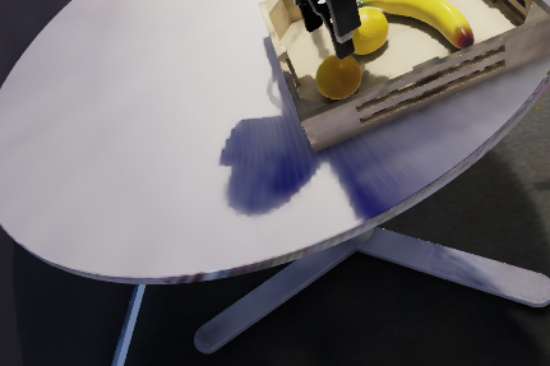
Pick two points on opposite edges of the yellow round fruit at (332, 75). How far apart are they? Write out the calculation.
True size ~ 5.4 cm
Endpoints: (316, 74), (361, 78)
Size in pixels = sqrt((361 - 316)**2 + (78 - 74)**2) = 45 px
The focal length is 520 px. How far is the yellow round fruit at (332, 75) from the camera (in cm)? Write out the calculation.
Distance = focal length * true size / size in pixels = 520 * 5.4 / 45 = 62.4 cm
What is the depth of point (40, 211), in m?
0.701
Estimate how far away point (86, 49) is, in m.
0.962
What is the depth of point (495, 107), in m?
0.568
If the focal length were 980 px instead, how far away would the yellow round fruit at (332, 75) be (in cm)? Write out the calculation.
Distance = focal length * true size / size in pixels = 980 * 5.4 / 45 = 117.6 cm
